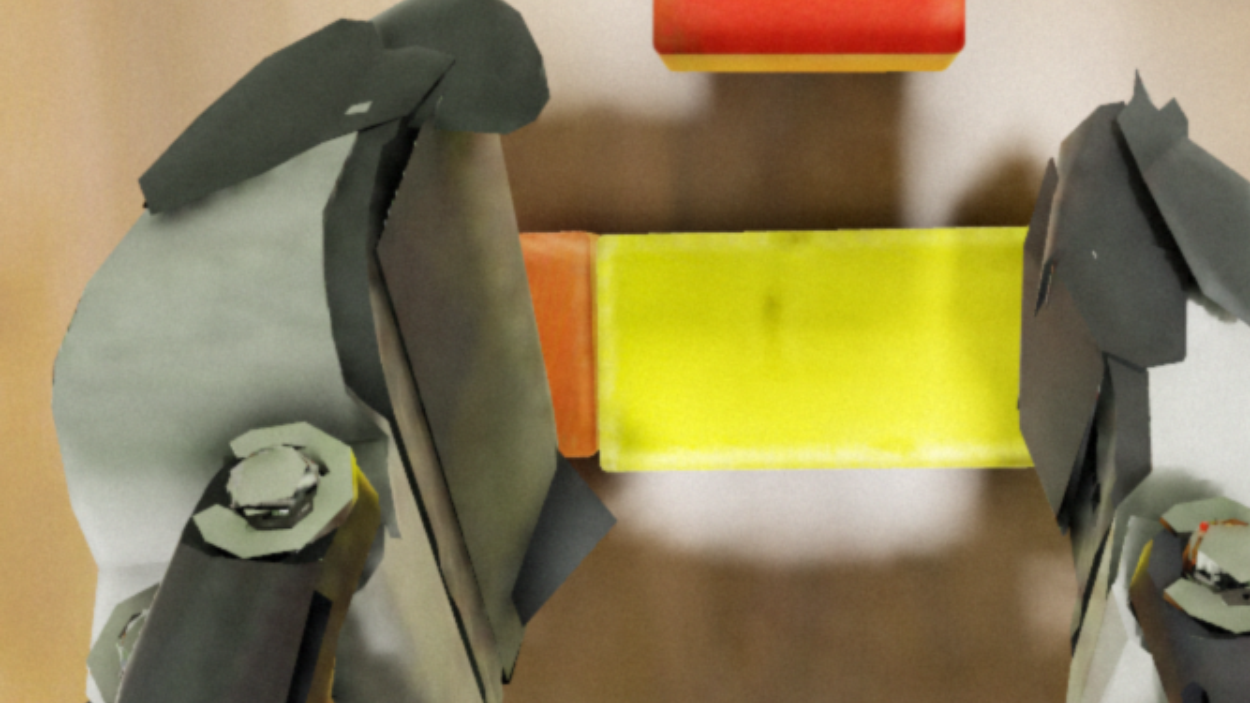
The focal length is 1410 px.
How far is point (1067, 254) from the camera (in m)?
0.11
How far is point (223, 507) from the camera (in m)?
0.08
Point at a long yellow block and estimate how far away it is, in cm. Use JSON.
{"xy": [945, 312], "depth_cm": 17.1}
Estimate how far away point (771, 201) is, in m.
0.19
